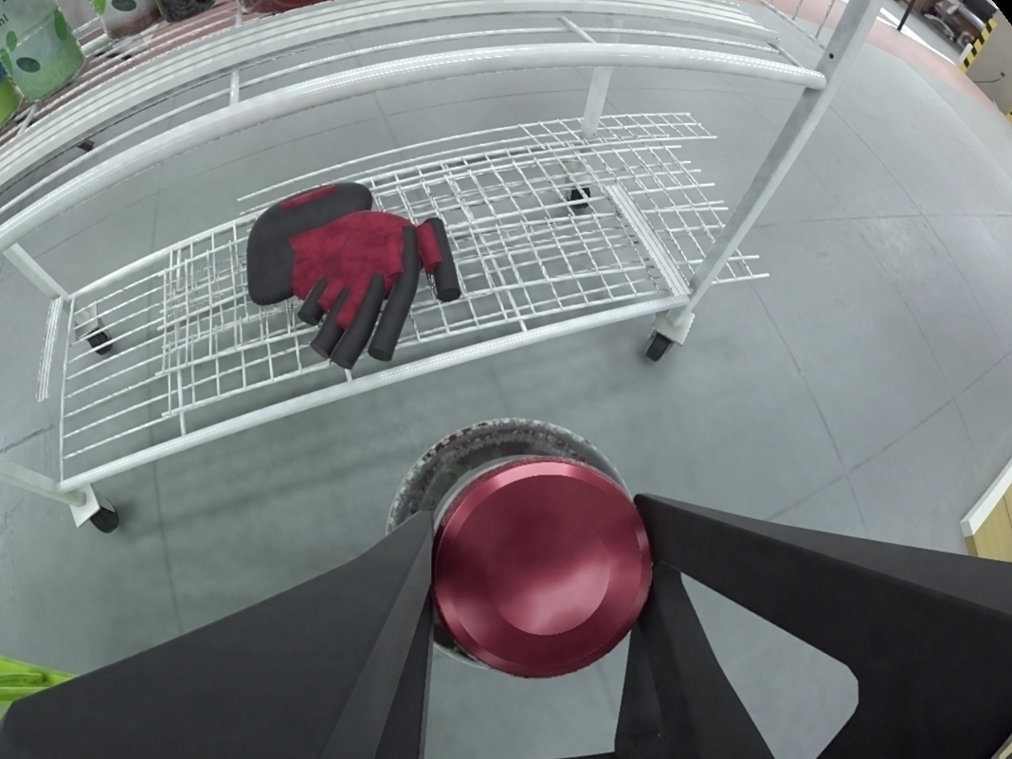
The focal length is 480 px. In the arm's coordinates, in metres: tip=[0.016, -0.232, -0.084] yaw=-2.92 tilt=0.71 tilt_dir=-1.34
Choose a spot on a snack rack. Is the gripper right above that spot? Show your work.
Snack rack: at (615, 54)
Where the gripper would land: (530, 534)
Gap right in the picture ≈ 0.058 m
Gap up in the picture ≈ 0.203 m
Picture right, in the arm's axes = (cos(yaw), sin(yaw)) = (cos(-2.92), sin(-2.92)) = (-0.976, -0.220)
Picture up, in the arm's axes = (-sin(yaw), cos(yaw)) = (0.220, -0.976)
Move = gap right × picture right + gap up × picture up = 0.058 × (-0.976, -0.220) + 0.203 × (0.220, -0.976) = (-0.012, -0.211) m
Target = tip + move = (0.016, -0.232) + (-0.012, -0.211) = (0.004, -0.443) m
Length of the move = √((-0.012)² + (-0.211)²) = 0.211 m
Lined up (within 0.02 m)? 0.211 ≥ 0.02, so no
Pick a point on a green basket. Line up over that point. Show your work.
Green basket: at (23, 677)
Where the gripper would land: (530, 534)
Gap right in the picture ≈ -0.336 m
Gap up in the picture ≈ -0.113 m
Picture right, in the arm's axes = (cos(yaw), sin(yaw)) = (cos(-2.92), sin(-2.92)) = (-0.976, -0.220)
Picture up, in the arm's axes = (-sin(yaw), cos(yaw)) = (0.220, -0.976)
Move = gap right × picture right + gap up × picture up = -0.336 × (-0.976, -0.220) + (-0.113) × (0.220, -0.976) = (0.303, 0.184) m
Target = tip + move = (0.016, -0.232) + (0.303, 0.184) = (0.319, -0.048) m
Length of the move = √(0.303² + 0.184²) = 0.354 m
Lined up already (within 0.02 m)? 0.354 ≥ 0.02, so no
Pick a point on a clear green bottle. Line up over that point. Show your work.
Clear green bottle: at (51, 72)
Where the gripper would land: (530, 534)
Gap right in the picture ≈ -0.276 m
Gap up in the picture ≈ 0.264 m
Picture right, in the arm's axes = (cos(yaw), sin(yaw)) = (cos(-2.92), sin(-2.92)) = (-0.976, -0.220)
Picture up, in the arm's axes = (-sin(yaw), cos(yaw)) = (0.220, -0.976)
Move = gap right × picture right + gap up × picture up = -0.276 × (-0.976, -0.220) + 0.264 × (0.220, -0.976) = (0.327, -0.197) m
Target = tip + move = (0.016, -0.232) + (0.327, -0.197) = (0.343, -0.429) m
Length of the move = √(0.327² + (-0.197)²) = 0.382 m
Lined up already (within 0.02 m)? 0.382 ≥ 0.02, so no
